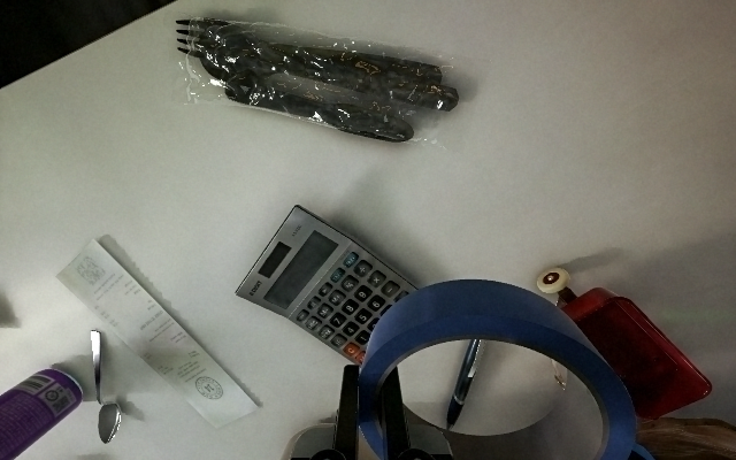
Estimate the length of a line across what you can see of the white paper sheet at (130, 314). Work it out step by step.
Actual span ≈ 24.5 cm
Opposite edges: (74, 258), (236, 419)
Apparent span = √((236 - 74)² + (419 - 258)²) = 228 px
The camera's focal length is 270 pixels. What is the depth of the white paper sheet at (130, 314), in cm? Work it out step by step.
Depth = focal length × actual span / apparent span = 270 × 24.5 / 228 = 29.0 cm
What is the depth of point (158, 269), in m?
0.266
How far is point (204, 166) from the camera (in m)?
0.222
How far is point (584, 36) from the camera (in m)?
0.159
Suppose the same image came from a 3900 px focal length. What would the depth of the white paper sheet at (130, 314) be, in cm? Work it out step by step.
Depth = focal length × actual span / apparent span = 3900 × 24.5 / 228 = 419.1 cm
